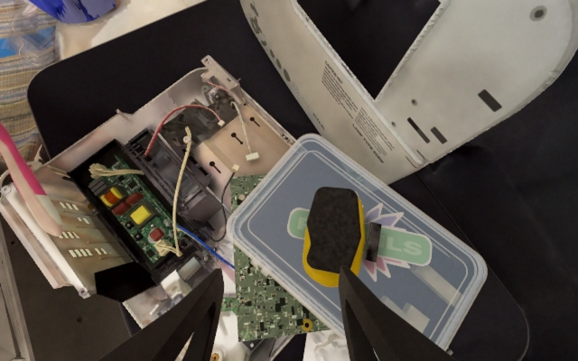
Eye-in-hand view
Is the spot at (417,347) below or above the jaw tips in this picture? below
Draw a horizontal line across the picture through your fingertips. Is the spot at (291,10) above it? yes
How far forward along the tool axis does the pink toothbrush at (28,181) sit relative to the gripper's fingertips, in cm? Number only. 4.7
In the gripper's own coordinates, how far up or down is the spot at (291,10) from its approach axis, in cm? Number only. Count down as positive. -14.1
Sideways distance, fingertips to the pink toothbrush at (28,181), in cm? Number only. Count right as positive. -15.9
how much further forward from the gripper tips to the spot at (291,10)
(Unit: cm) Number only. 17.5
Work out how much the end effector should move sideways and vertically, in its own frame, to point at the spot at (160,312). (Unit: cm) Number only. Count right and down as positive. [-13.7, 14.9]
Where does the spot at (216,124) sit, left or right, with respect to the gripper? left
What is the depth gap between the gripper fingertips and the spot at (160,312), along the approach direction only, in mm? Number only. 90
